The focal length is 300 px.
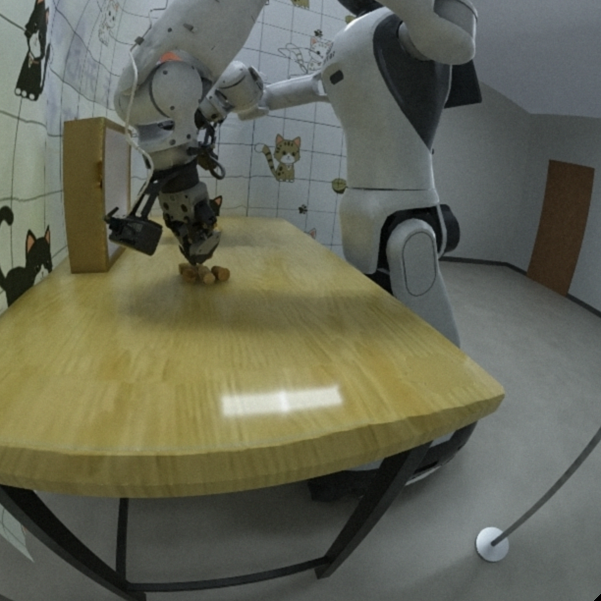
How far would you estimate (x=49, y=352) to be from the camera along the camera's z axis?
0.236 m

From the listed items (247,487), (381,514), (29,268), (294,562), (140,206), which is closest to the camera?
(247,487)

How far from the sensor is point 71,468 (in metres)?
0.137

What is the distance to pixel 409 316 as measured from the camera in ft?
1.391

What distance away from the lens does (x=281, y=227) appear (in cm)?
94.0

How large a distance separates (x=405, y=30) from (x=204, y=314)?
61.6cm

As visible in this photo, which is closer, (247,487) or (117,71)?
(247,487)

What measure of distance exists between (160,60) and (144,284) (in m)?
0.860

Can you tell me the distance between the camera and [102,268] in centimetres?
44.4

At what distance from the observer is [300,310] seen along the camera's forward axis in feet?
1.322

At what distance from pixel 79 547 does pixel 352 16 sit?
5.624 ft

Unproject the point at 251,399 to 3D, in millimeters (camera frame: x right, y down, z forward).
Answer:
(-39, 81, 239)

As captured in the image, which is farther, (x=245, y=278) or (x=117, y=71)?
(x=117, y=71)

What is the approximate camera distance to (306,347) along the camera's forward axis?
0.323 m

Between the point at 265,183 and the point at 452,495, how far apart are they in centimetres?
133.3

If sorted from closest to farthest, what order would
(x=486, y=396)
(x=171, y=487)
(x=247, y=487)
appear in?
(x=171, y=487)
(x=247, y=487)
(x=486, y=396)

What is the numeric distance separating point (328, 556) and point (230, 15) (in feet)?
3.186

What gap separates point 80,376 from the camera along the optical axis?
219 mm

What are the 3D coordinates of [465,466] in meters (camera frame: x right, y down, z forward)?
(0.674, 0.660, 0.968)

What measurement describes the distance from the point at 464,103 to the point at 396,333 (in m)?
0.635

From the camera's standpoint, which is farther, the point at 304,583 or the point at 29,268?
the point at 304,583

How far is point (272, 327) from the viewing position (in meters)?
0.353

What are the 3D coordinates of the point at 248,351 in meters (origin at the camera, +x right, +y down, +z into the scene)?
(-0.052, 0.052, 0.303)
